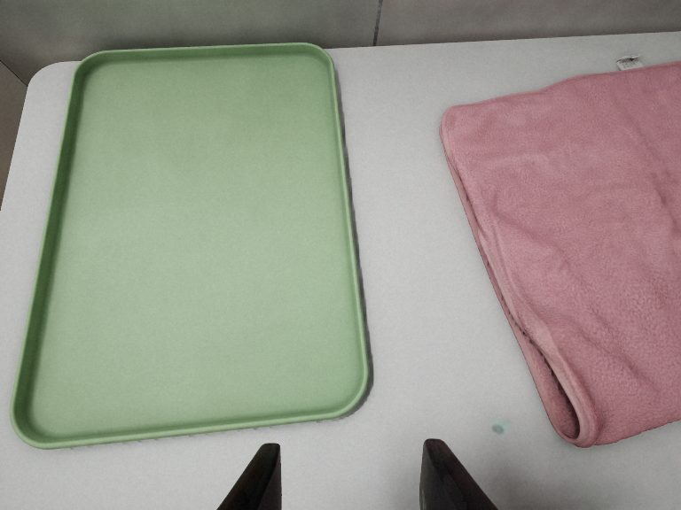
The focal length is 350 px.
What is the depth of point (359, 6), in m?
0.36
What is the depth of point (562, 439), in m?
0.27
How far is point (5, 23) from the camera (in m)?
0.34
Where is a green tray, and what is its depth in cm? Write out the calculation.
Position in the image: (138, 280)
Edge pixels: (38, 254), (351, 221)
Size in pixels = sqrt((351 - 38)**2 + (254 - 221)**2) = 315 px
Actual size ~ 26.9 cm
Depth = focal length * actual size / size in pixels = 350 * 26.9 / 315 = 29.9 cm
